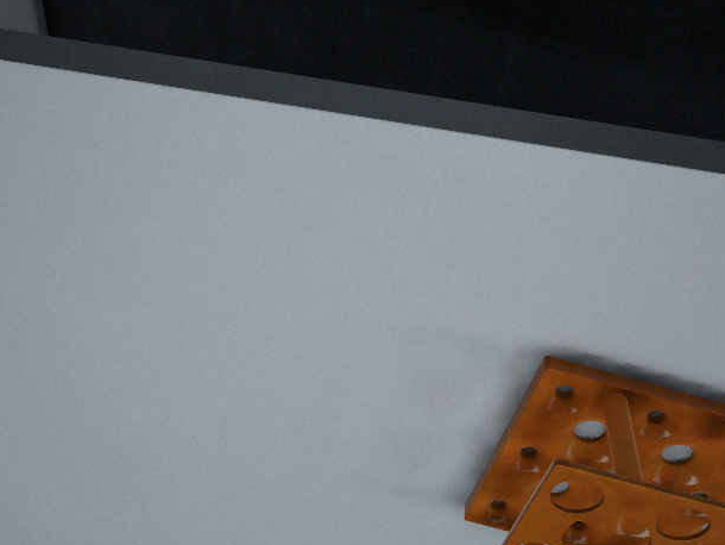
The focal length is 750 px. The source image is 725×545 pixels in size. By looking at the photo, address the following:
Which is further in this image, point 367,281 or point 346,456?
point 346,456

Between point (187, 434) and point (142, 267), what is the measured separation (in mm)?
92

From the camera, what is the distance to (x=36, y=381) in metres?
0.33

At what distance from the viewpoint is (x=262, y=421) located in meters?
0.32

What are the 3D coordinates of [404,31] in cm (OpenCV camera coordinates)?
(5.4, -30.9, 96.3)

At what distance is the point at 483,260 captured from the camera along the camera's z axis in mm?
259

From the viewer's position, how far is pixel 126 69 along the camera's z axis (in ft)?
0.80

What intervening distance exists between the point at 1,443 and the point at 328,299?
0.622ft

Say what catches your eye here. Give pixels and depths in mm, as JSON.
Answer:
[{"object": "orange test tube rack", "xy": [615, 520], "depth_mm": 323}]

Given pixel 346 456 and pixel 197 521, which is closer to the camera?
pixel 346 456

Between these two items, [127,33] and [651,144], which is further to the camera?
[127,33]

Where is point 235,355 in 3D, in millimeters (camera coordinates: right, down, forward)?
(-51, 33, 302)

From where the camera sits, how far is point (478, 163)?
23.8cm

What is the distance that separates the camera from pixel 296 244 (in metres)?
0.27

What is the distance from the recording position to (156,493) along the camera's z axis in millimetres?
364

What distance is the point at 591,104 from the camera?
3.237 feet

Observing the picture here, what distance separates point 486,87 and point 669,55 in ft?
0.75

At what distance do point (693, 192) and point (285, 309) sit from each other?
0.15 metres
